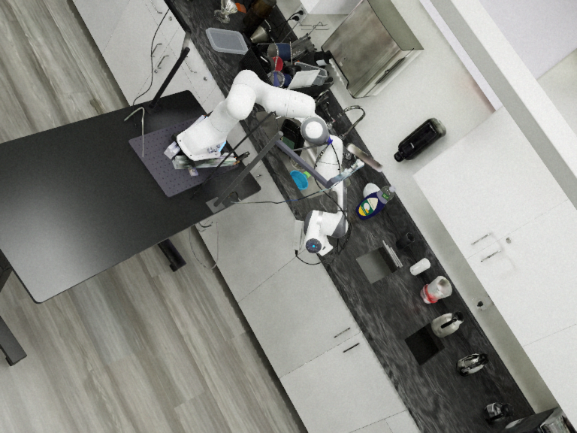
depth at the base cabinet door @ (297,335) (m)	3.15
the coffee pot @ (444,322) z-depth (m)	2.98
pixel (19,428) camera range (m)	2.60
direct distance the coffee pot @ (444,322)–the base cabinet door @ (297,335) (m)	0.73
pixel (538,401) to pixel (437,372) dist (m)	0.54
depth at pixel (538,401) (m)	2.99
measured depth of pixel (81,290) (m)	3.06
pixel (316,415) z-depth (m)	3.19
